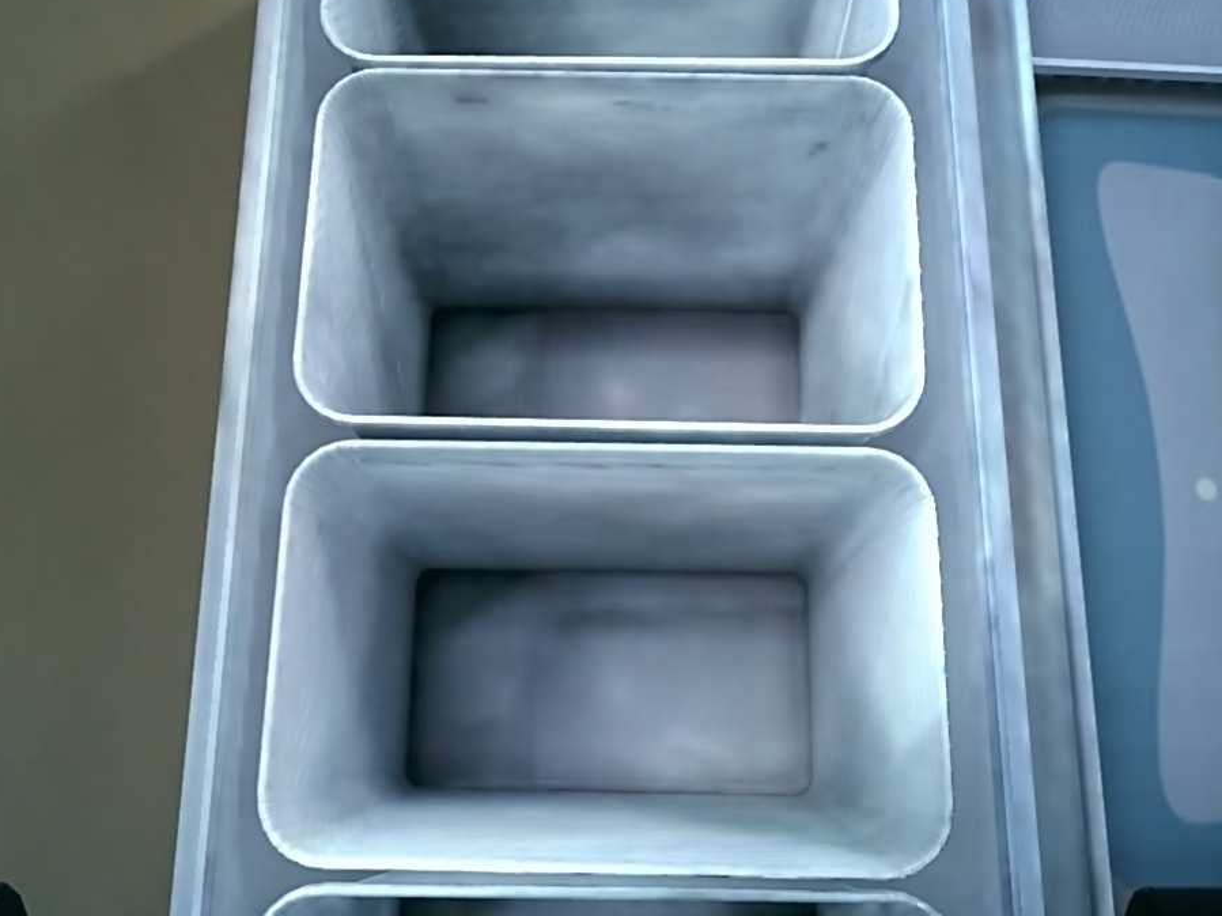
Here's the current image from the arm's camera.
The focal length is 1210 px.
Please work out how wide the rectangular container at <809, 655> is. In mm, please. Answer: 57
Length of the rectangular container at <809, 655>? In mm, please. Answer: 93
